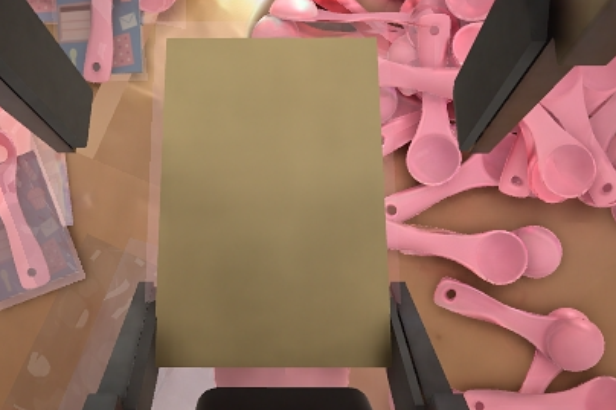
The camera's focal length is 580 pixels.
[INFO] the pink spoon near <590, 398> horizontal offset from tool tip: 22.7 cm to the right
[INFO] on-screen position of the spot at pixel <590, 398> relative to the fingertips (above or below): below
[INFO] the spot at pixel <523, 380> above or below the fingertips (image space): below
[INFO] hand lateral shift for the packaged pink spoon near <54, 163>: 15.0 cm to the left
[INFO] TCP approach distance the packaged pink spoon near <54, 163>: 24.1 cm
